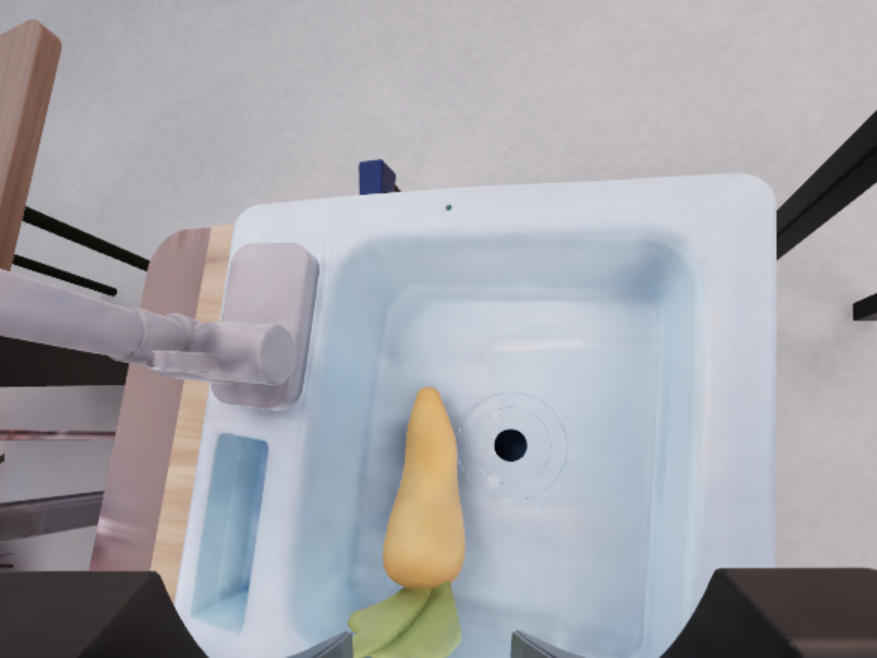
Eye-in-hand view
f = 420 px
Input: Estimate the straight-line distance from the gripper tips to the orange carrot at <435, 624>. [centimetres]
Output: about 5.4 centimetres
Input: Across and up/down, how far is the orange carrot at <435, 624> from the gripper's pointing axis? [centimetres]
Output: right 0.2 centimetres, then down 3.7 centimetres
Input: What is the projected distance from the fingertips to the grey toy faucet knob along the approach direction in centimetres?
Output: about 6.0 centimetres
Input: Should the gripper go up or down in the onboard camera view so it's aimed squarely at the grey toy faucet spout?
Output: up
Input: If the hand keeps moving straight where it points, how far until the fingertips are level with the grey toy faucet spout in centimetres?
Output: about 2.7 centimetres
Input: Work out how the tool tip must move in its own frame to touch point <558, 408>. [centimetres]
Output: right 7.1 centimetres, then up 3.7 centimetres, then forward 11.1 centimetres
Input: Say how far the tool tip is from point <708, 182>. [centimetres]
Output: about 21.0 centimetres
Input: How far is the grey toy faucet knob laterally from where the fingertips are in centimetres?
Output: left 8.4 centimetres
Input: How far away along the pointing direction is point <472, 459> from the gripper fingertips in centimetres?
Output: about 11.2 centimetres
